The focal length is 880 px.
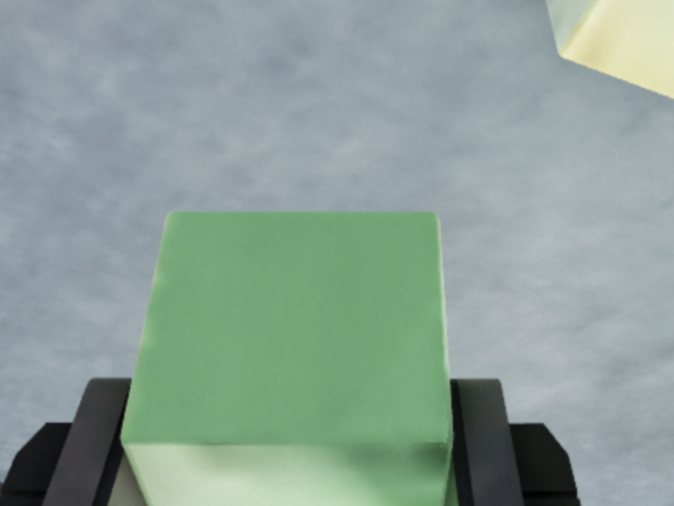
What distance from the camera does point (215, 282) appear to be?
4.16 inches

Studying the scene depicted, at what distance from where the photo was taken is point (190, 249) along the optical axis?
0.11m

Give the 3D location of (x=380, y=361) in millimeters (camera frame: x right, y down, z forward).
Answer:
(5, 12, 97)

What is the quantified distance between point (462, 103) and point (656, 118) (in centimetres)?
3.9

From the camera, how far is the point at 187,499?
9.9cm

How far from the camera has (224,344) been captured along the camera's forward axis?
0.10m

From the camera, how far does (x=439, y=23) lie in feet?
0.54

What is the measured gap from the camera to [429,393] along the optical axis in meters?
0.09

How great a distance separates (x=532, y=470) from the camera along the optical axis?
0.09 metres

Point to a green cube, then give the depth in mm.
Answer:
[259,356], 98 mm

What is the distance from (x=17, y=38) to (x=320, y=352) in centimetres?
10.4

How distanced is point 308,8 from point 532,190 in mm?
63

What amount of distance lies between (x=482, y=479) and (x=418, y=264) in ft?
0.10

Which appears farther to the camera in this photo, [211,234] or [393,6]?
[393,6]

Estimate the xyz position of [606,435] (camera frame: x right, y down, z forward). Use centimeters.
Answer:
(8.2, 5.5, 26.0)

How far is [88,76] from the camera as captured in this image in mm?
175

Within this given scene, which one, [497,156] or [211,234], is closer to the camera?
[211,234]
